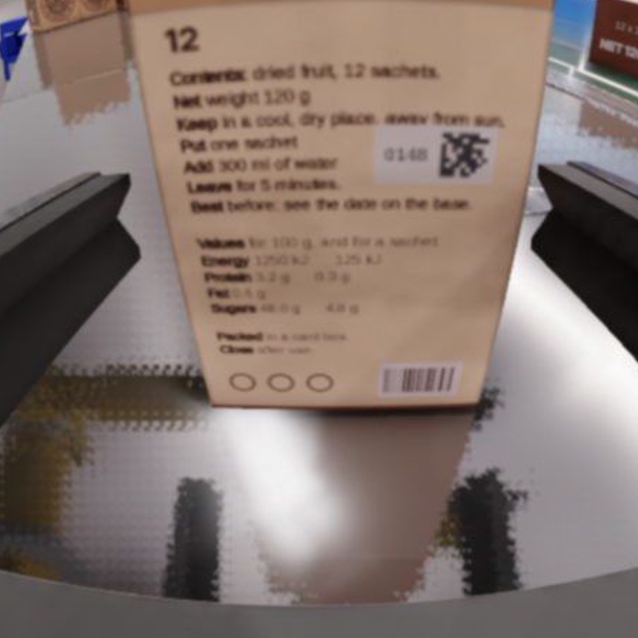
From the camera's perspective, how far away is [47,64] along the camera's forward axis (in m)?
0.50

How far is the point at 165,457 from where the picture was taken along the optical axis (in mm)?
135

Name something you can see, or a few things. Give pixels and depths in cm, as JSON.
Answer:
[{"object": "tan box", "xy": [393, 4], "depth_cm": 7.5}]

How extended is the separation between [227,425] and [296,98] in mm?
89

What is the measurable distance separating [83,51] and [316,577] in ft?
2.03

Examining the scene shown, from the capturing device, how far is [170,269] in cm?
19.6

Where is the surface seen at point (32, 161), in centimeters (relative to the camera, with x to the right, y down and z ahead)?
(-17.7, -9.4, 28.6)

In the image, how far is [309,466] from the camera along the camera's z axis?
0.434 ft

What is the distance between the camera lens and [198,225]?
0.10m

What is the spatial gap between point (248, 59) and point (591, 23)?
773mm

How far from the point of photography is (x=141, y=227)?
0.724 ft

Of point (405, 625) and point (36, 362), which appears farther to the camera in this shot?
point (36, 362)

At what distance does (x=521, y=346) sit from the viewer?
0.16 m

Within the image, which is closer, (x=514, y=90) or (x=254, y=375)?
(x=514, y=90)

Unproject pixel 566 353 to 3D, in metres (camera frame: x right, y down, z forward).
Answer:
(0.078, 0.012, 0.156)

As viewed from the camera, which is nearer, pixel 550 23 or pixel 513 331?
pixel 550 23

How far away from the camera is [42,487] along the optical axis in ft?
0.41

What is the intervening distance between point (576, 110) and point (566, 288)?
0.702 feet
